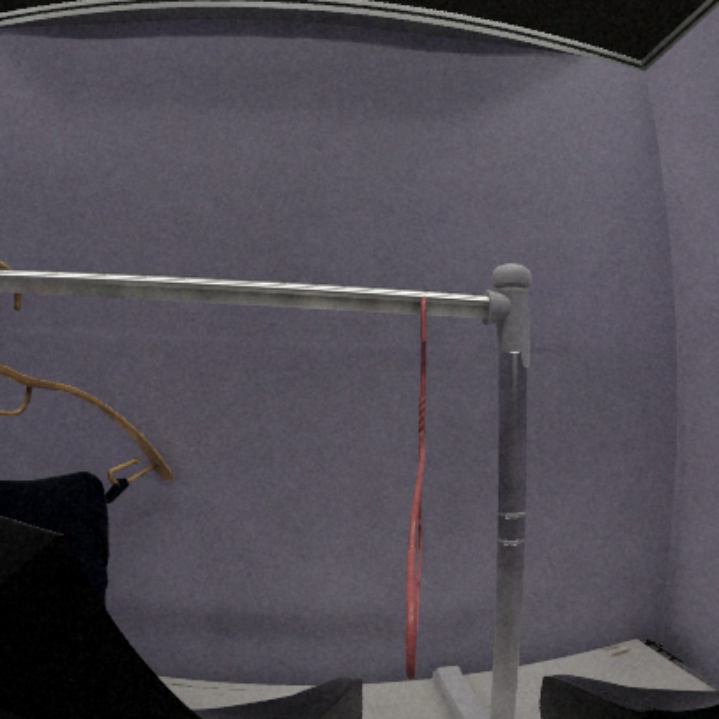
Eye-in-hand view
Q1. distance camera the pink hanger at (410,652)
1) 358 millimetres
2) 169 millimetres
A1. 2) 169 millimetres

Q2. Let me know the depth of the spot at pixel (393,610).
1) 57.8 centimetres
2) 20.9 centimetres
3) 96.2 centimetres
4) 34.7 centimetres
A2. 1) 57.8 centimetres

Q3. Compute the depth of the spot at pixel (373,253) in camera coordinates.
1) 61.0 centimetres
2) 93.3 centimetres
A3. 1) 61.0 centimetres

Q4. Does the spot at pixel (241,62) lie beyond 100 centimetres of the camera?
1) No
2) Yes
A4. 1) No

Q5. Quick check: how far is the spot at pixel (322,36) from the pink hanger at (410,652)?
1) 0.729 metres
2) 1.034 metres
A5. 1) 0.729 metres

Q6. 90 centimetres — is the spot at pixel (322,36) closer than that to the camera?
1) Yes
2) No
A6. 1) Yes

